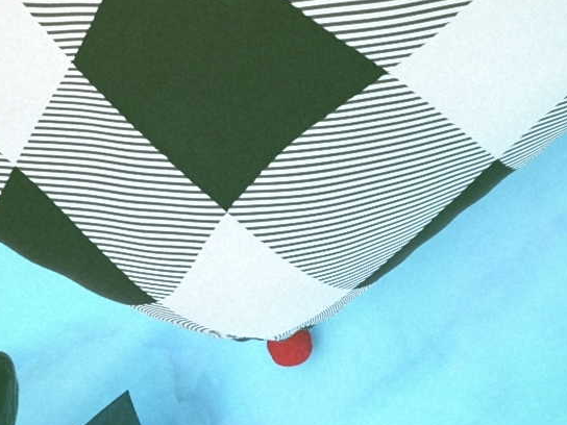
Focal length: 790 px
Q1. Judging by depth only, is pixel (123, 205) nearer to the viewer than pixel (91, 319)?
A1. yep

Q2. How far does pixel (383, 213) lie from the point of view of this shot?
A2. The distance between the camera and pixel (383, 213) comes out to 34.6 centimetres.

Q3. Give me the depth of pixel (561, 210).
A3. The photo places pixel (561, 210) at a depth of 45.5 centimetres.

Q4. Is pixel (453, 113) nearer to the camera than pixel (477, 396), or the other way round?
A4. Checking pixel (477, 396) against pixel (453, 113), the one with less depth is pixel (453, 113).

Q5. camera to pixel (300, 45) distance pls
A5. From the lens, pixel (300, 45) is about 28.8 centimetres away.

